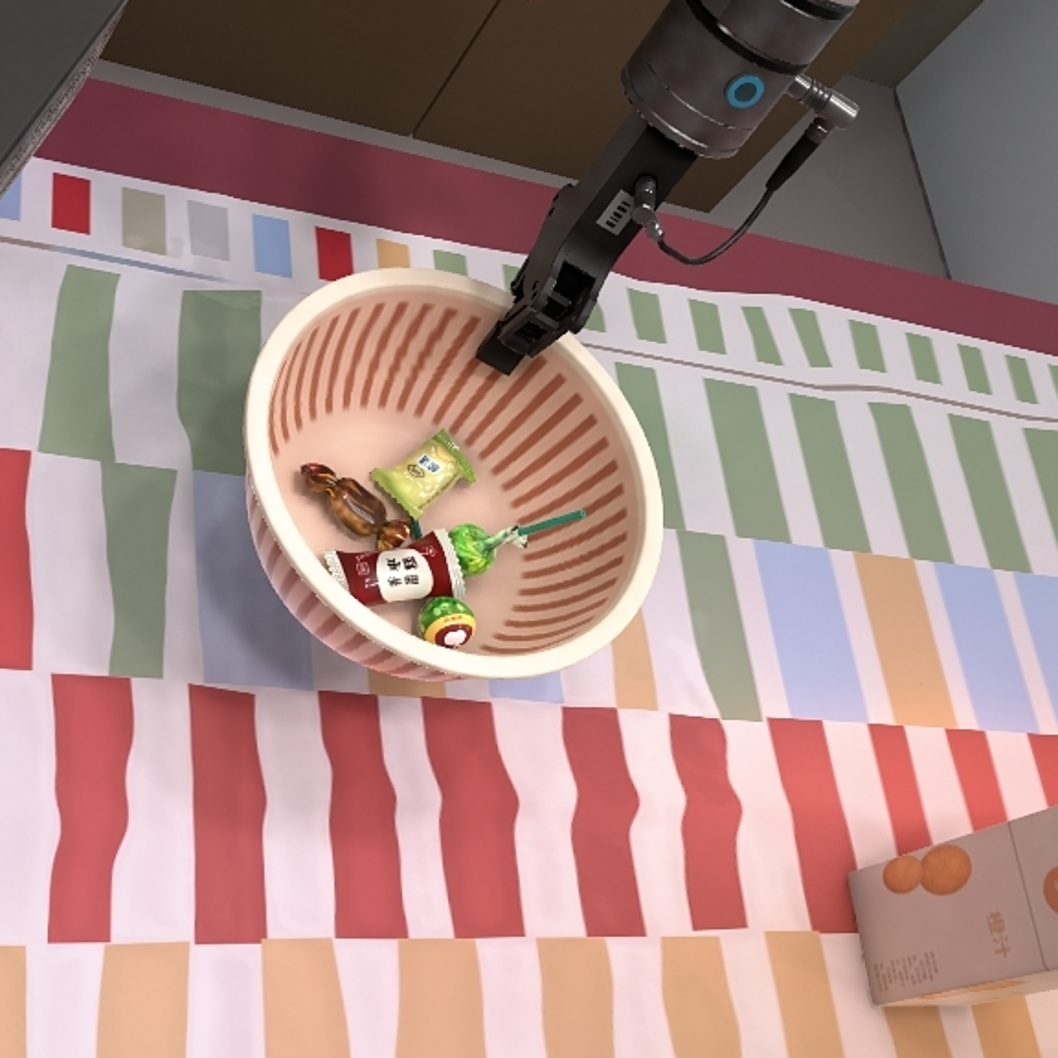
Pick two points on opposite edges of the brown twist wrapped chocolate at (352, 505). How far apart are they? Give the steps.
True size ≈ 5.7 cm
Opposite edges: (301, 469), (403, 541)
Apparent size = √((403 - 301)² + (541 - 469)²) = 125 px
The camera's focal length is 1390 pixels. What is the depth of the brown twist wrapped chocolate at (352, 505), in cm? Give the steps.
Depth = focal length × true size / apparent size = 1390 × 5.7 / 125 = 63.4 cm
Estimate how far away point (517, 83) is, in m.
1.828
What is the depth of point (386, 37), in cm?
174.0
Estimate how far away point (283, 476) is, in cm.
63.8
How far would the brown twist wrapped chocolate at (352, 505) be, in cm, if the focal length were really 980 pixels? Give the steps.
Depth = focal length × true size / apparent size = 980 × 5.7 / 125 = 44.7 cm
